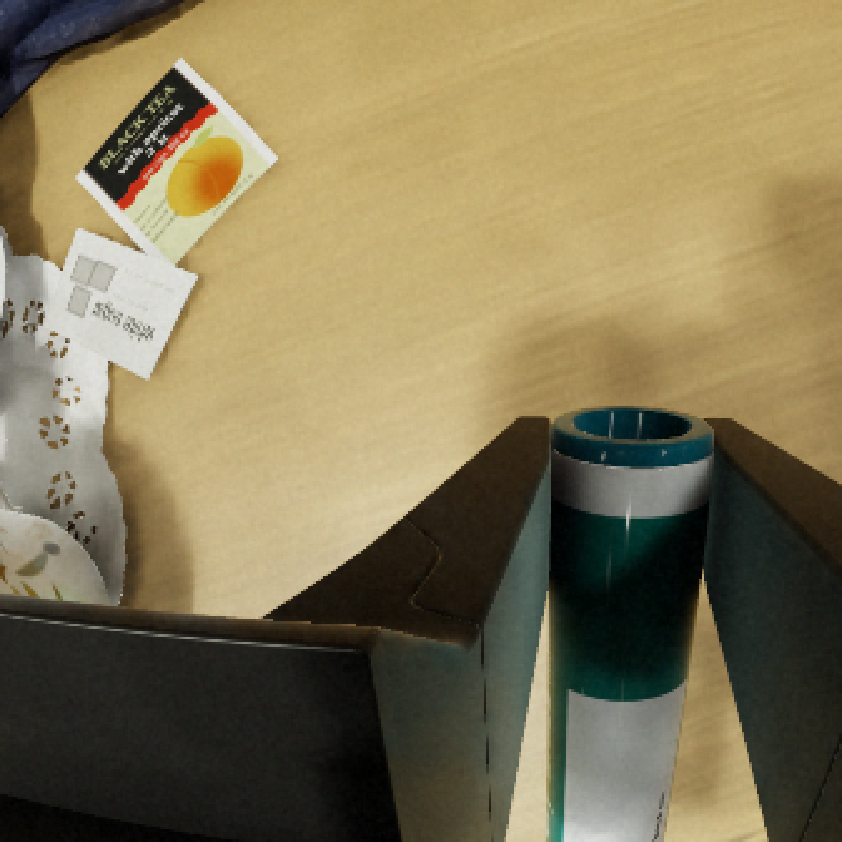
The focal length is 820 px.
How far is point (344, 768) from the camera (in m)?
0.034
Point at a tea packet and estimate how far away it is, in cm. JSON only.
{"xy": [169, 199], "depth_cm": 25.8}
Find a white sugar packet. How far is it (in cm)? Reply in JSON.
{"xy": [116, 289], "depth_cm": 25.4}
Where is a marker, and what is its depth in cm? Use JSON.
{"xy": [612, 758], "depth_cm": 9.5}
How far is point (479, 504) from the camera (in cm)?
7.4
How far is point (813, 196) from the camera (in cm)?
23.8
